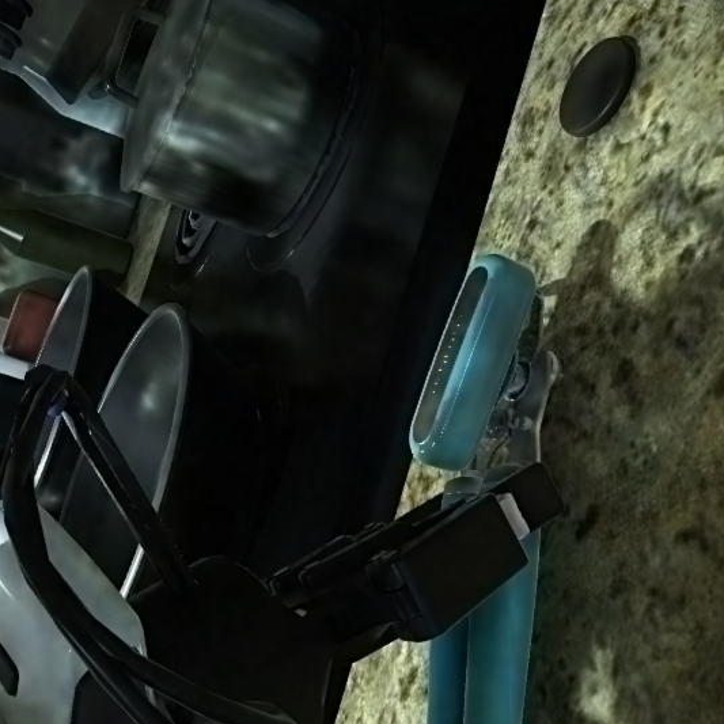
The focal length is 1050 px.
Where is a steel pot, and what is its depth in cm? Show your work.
Location: (235, 102)
Edges: (188, 76), (334, 132)
Apparent size = √((334 − 188)² + (132 − 76)²) = 156 px
Physical size ≈ 11.3 cm
Distance = focal length × physical size / apparent size = 1050 × 11.3 / 156 = 76.1 cm
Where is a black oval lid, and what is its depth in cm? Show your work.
Location: (614, 68)
Edges: (573, 135), (621, 38)
Apparent size = √((621 − 573)² + (135 − 38)²) = 108 px
Physical size ≈ 4.8 cm
Distance = focal length × physical size / apparent size = 1050 × 4.8 / 108 = 46.7 cm
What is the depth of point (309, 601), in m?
0.34
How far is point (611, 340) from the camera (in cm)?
42.3
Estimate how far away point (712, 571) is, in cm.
33.6
